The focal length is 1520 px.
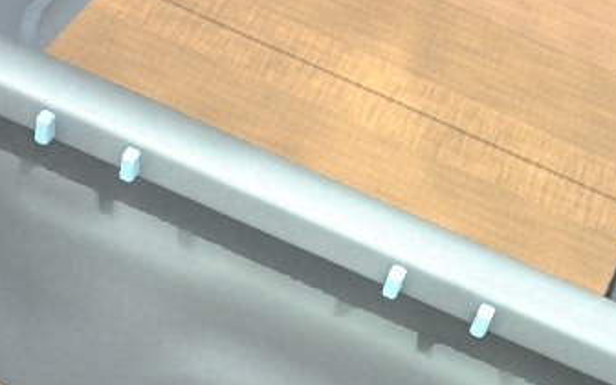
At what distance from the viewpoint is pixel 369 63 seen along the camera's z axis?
2.462 ft

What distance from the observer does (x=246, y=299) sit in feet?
2.33

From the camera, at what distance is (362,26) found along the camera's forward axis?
767 millimetres

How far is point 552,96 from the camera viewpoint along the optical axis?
76.1 cm

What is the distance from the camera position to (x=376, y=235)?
60.0 centimetres

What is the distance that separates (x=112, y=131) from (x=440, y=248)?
0.457 ft

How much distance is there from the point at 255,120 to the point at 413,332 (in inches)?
4.92

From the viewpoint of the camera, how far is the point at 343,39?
0.76m

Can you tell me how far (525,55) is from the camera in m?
0.78

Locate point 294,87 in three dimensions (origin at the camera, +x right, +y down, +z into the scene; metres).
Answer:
(-0.006, -0.050, 0.729)

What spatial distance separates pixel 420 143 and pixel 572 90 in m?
0.10

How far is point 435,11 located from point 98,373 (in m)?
0.26

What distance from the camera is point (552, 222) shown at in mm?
702

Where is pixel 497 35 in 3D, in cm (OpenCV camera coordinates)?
(9.8, -8.1, 78.3)

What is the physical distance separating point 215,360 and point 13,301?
0.12 m

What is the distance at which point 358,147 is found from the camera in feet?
2.33

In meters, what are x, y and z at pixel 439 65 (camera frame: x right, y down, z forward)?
(0.066, -0.064, 0.759)
